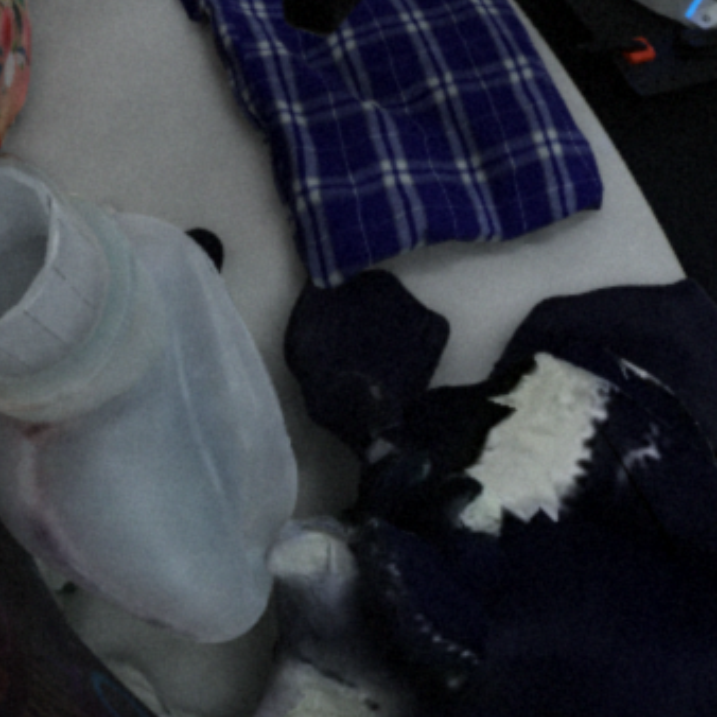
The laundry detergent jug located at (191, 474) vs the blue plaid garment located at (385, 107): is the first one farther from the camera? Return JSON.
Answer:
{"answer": false}
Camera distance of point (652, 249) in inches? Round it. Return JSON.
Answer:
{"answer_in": 18}
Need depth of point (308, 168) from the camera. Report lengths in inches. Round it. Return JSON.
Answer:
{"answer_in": 16}
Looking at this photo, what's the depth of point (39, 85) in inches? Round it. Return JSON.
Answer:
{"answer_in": 18}
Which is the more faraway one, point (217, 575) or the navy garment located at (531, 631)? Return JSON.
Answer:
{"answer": "navy garment located at (531, 631)"}
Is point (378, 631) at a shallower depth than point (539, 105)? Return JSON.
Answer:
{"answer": true}
